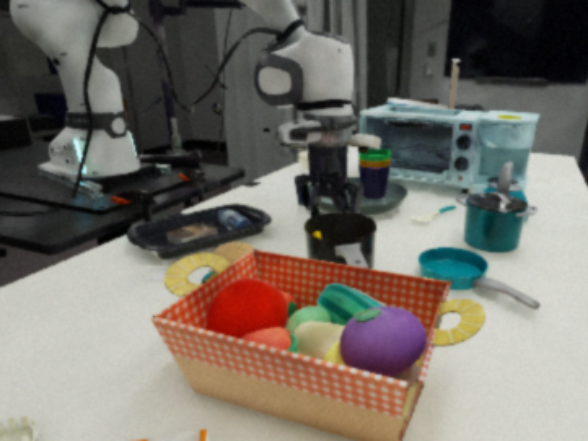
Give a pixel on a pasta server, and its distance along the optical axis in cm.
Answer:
[23, 438], 40.8 cm

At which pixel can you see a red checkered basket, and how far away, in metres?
(209,355), 0.420 metres

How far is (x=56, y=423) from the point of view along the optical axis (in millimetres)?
452

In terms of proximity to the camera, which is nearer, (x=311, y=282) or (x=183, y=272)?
(x=183, y=272)

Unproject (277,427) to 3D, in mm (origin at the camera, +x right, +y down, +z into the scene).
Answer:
(-12, 199, 417)

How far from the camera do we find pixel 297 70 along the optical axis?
2.382ft

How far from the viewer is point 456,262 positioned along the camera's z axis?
0.716 meters

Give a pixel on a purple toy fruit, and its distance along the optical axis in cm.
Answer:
[377, 347], 35.3 cm

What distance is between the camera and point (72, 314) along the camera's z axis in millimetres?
639

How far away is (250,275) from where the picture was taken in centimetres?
56.1

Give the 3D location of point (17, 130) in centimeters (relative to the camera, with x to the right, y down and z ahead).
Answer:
(-86.3, -28.6, 156.3)

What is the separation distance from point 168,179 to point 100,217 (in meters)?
0.246

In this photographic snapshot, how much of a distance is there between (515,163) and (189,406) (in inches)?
38.42

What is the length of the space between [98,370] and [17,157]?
115.9 cm

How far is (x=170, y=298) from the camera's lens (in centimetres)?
66.4

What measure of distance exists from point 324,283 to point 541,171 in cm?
113.1

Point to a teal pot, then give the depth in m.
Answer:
(489, 225), 0.731 m

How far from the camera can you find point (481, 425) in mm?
391

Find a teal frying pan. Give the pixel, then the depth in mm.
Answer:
[450, 269], 694 mm

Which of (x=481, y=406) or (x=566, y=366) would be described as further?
(x=566, y=366)

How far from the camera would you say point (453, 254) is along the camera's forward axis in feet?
2.365
